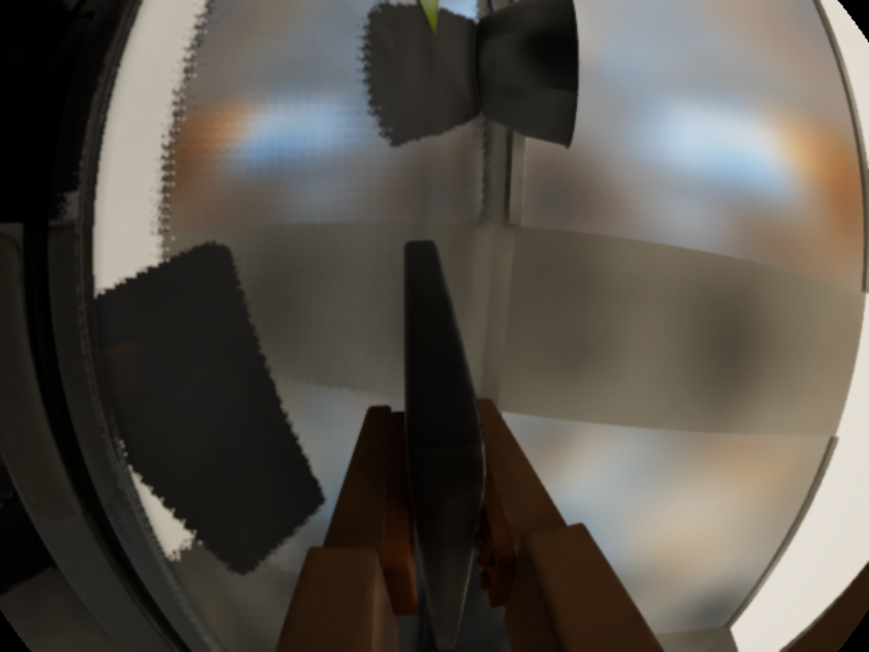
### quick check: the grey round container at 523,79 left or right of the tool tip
right

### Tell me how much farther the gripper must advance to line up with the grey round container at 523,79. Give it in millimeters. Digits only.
324

